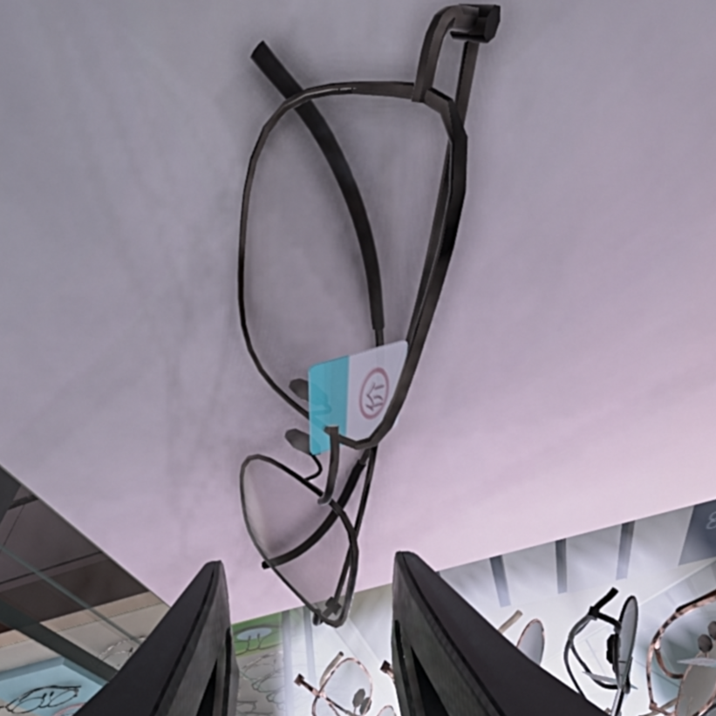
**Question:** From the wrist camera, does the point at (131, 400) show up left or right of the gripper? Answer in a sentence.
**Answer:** The point at (131, 400) is positioned to the gripper's left.

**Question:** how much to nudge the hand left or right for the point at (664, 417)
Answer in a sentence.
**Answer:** Centering the tool tip on the point at (664, 417) calls for a sideways translation of 3.5 inches to the right.

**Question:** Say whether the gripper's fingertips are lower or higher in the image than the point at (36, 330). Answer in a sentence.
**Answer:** In the image, the gripper's fingertips appear lower than the point at (36, 330).

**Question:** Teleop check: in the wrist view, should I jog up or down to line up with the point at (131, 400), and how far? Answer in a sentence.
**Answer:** In end-effector coordinates, the vertical delta from the gripper's pointing axis to the point at (131, 400) is 1.2 inches up.

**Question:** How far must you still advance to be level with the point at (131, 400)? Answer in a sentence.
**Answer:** Along where the gripper points, the separation between its tips and the point at (131, 400) is 1.0 inches.

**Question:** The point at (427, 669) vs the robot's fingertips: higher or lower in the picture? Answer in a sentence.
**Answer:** In the picture, the point at (427, 669) appears lower than the robot's fingertips.

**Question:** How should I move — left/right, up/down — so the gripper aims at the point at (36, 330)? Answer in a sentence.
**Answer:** To line the gripper up with the point at (36, 330), it should move 2.0 inches to the left and 1.9 inches up.

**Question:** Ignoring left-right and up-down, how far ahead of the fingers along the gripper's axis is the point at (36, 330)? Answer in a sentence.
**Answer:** The axial distance from the jaws to the point at (36, 330) is 0.8 inches.

